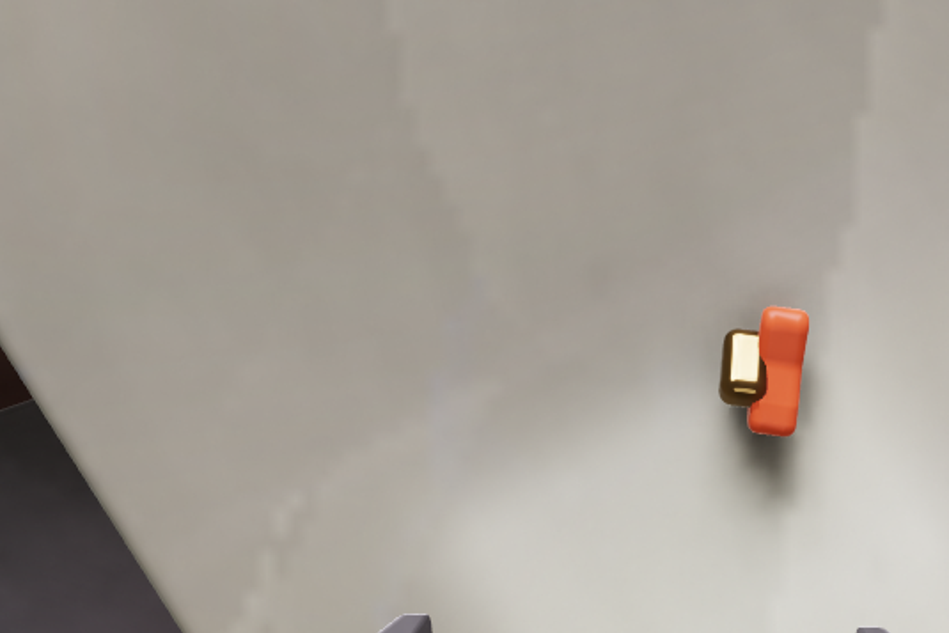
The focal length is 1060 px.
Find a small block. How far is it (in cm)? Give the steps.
Pixel: (758, 375)
Endpoints: (753, 432), (769, 307)
Apparent size = √((769 - 753)² + (432 - 307)²) = 126 px
Physical size ≈ 2.2 cm
Depth = focal length · physical size / apparent size = 1060 · 2.2 / 126 = 18.5 cm
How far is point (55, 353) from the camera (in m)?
0.20
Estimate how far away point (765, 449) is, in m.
0.20
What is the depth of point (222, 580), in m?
0.21
